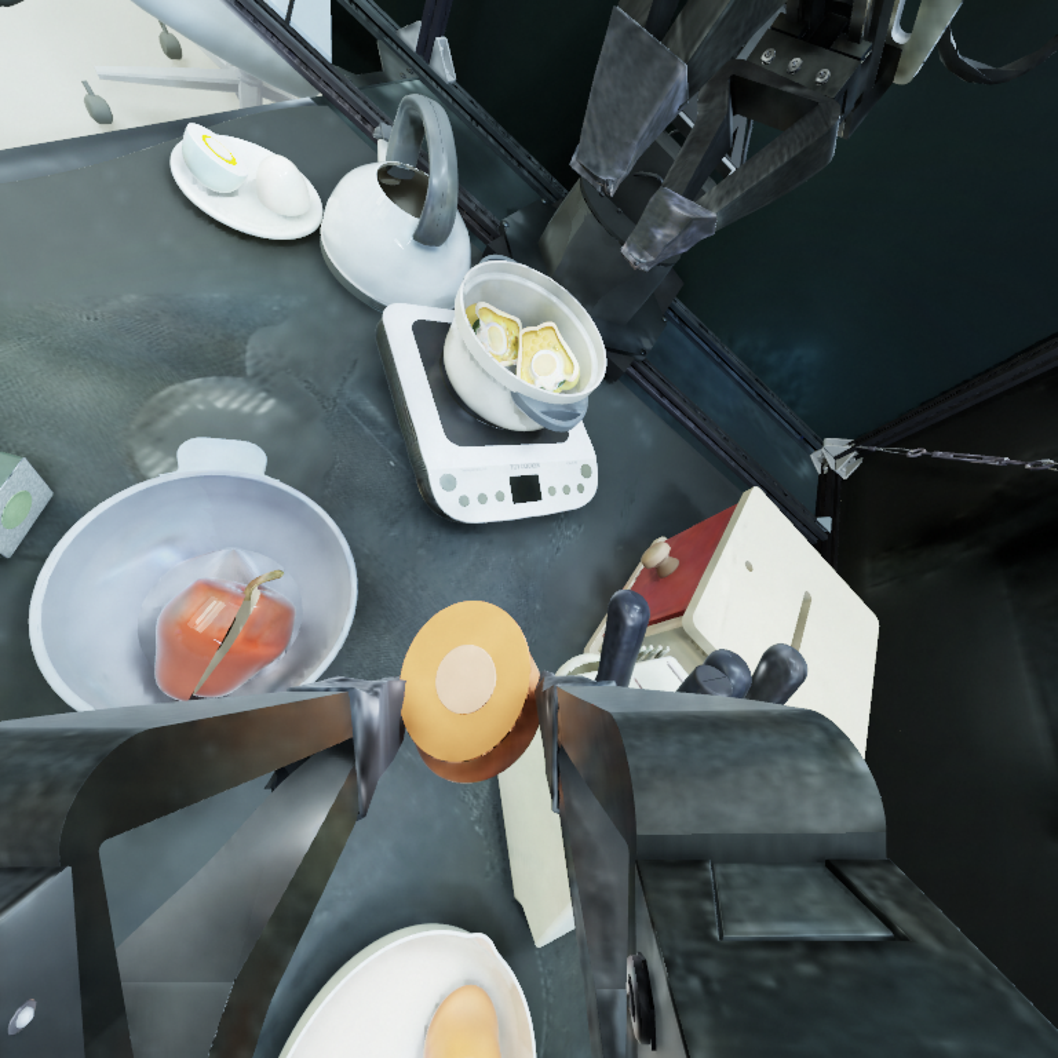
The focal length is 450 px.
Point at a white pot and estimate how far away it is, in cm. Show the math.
Location: (504, 393)
Opposite edges: (454, 316), (596, 387)
Apparent span = √((596 − 454)² + (387 − 316)²) = 159 px
True span ≈ 11.2 cm
Depth = focal length × true span ÷ apparent span = 450 × 11.2 ÷ 159 = 31.7 cm
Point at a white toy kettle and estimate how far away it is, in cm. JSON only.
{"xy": [371, 254], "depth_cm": 33.7}
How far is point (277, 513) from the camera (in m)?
0.247
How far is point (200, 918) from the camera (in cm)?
6.0
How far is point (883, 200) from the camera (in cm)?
46.1
